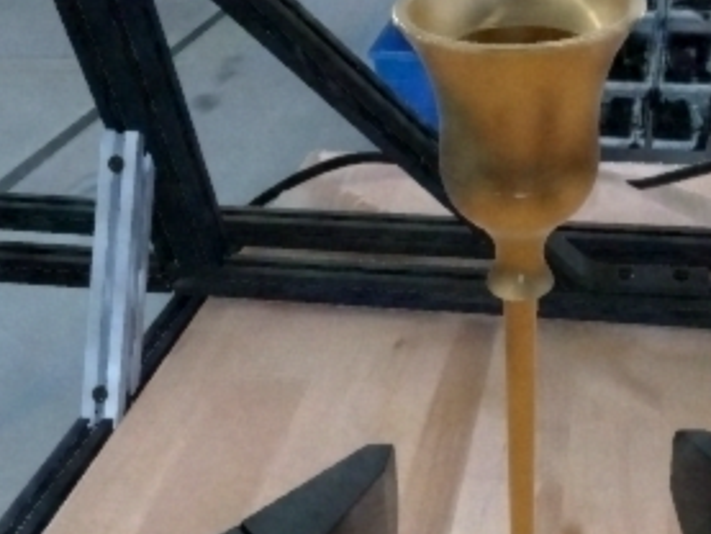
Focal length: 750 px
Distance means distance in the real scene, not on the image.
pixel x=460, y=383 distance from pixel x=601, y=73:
30.4 cm
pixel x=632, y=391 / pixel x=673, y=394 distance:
2.1 cm
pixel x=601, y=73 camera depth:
9.6 cm
